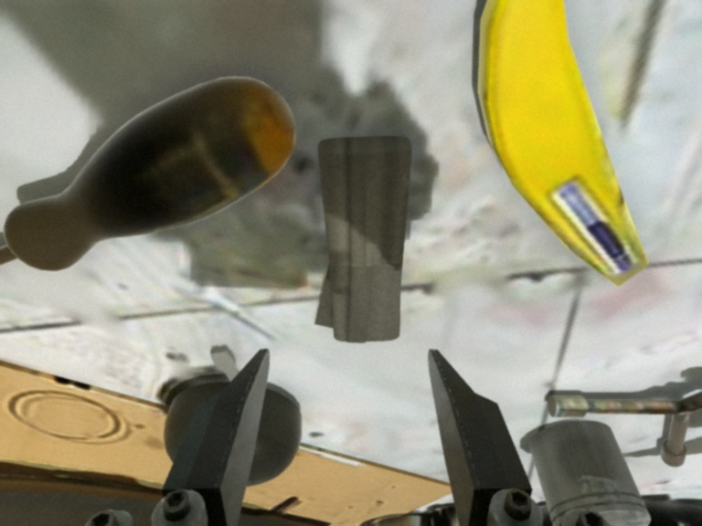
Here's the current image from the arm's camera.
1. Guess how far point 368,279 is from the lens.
18.6 cm
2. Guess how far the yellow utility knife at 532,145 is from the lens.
14.3 cm
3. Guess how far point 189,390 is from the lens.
25.3 cm
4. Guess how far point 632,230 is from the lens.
16.8 cm
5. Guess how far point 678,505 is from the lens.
40.1 cm
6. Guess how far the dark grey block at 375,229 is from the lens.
16.8 cm
